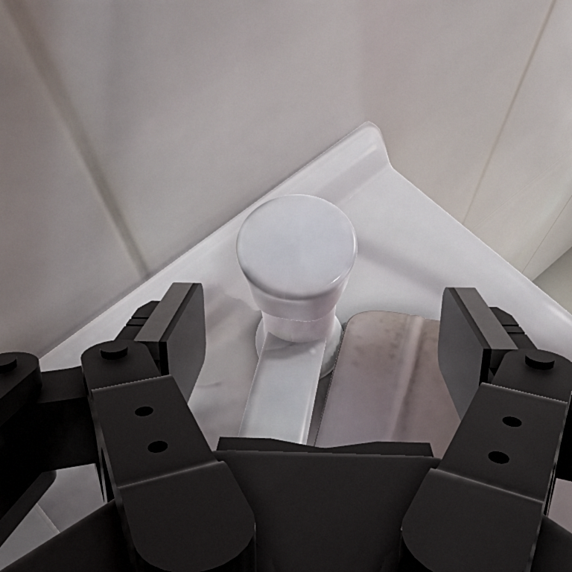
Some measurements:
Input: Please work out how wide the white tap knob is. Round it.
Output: 4 centimeters
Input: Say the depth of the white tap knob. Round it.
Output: 20 centimeters
